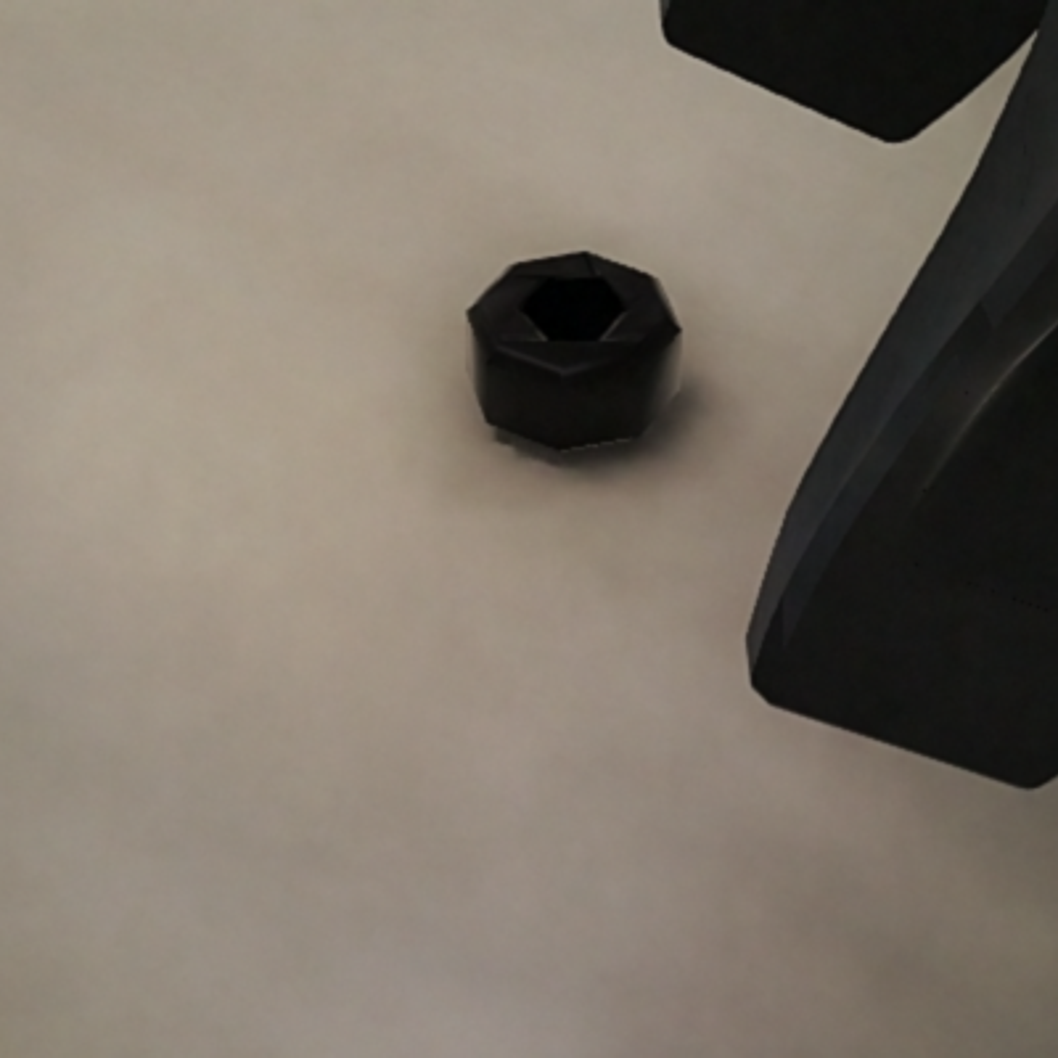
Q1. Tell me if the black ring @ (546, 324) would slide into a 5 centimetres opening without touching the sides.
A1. Yes.

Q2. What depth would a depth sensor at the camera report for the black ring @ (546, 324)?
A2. 30.6 centimetres.

